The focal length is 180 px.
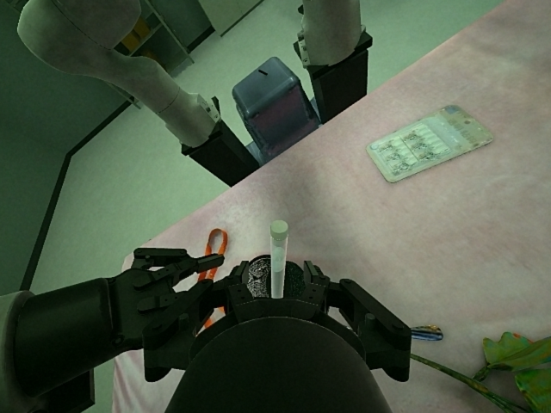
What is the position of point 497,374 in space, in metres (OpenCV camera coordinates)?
(0.267, 0.202, 0.218)

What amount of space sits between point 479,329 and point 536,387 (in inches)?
2.31

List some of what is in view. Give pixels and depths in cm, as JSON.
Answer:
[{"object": "fork", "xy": [438, 335], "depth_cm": 24.7}, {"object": "slender cylinder", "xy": [276, 287], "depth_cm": 28.6}, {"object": "artificial flower bouquet", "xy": [537, 384], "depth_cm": 18.2}, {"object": "orange lanyard", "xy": [224, 248], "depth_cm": 44.0}]

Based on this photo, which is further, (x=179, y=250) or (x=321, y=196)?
(x=321, y=196)

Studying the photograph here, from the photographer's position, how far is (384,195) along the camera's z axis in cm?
34.2

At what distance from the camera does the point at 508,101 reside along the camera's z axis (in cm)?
31.6

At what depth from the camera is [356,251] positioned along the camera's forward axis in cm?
32.6

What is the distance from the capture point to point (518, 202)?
0.868 ft

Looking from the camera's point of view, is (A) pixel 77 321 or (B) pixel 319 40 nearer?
(A) pixel 77 321

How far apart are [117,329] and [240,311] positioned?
0.497 feet

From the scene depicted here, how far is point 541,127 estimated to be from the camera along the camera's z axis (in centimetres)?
28.5

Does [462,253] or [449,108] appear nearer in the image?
[462,253]

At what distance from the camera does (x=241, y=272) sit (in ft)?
0.524

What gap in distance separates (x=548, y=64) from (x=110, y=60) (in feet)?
2.830

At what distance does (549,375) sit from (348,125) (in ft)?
1.477

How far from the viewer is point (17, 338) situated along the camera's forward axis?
12.4 cm

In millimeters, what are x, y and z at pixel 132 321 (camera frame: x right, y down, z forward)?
(-135, 109, 171)

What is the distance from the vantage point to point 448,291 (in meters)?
0.261
